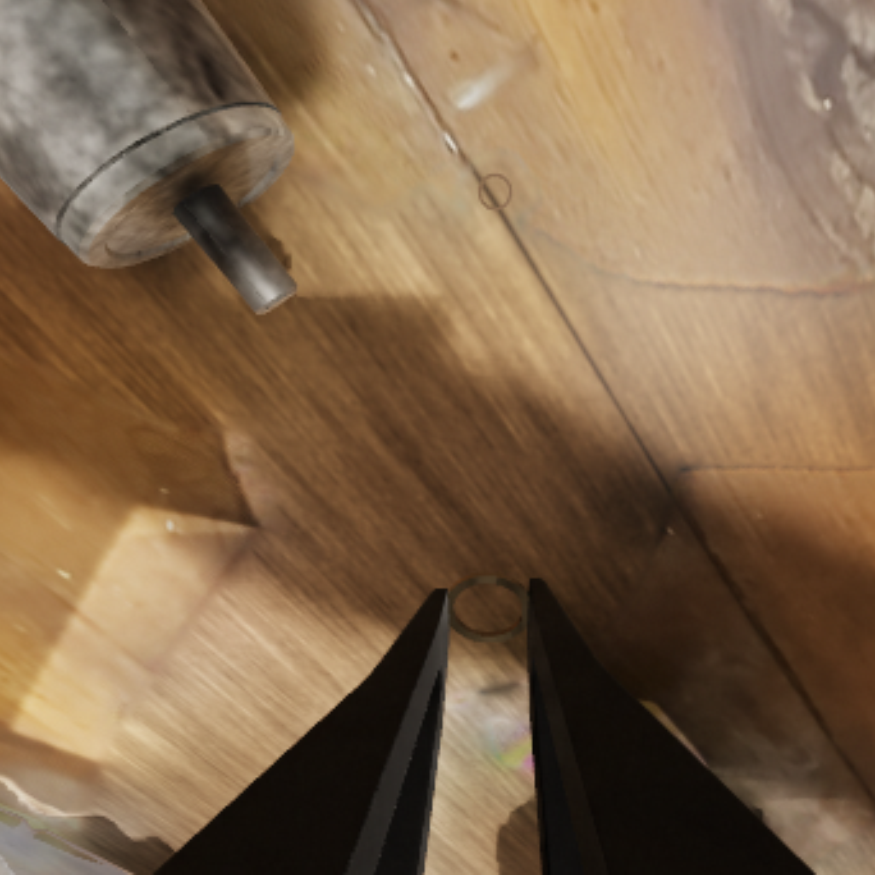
**Question:** Still short of the silver motor rotor after the jaws advance 30 millimetres straight ahead?
[A] Yes
[B] No
**Answer:** [B] No

**Question:** Which way must you shift to be aligned with the silver motor rotor: left or right?
[A] right
[B] left
**Answer:** [B] left

**Question:** I'm the arm. In my wrist camera, how far is the silver motor rotor above or below where I'm pointing?
[A] 90 millimetres down
[B] 90 millimetres up
**Answer:** [B] 90 millimetres up

